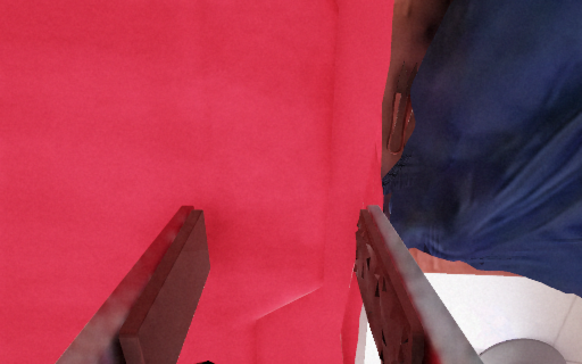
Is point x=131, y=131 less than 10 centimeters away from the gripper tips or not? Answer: Yes.
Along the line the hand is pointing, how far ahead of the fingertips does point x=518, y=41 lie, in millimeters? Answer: 244 millimeters.
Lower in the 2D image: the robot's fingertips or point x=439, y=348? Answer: Point x=439, y=348.
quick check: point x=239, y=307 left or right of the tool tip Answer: Left.
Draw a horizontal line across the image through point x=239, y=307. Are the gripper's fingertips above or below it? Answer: Above.
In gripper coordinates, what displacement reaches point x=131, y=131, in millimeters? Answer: 48 millimeters left, 28 millimeters up, 18 millimeters forward.
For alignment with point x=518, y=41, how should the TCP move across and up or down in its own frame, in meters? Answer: 0.218 meters right, 0.057 meters up.
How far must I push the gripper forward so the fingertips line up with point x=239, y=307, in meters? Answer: 0.010 meters.
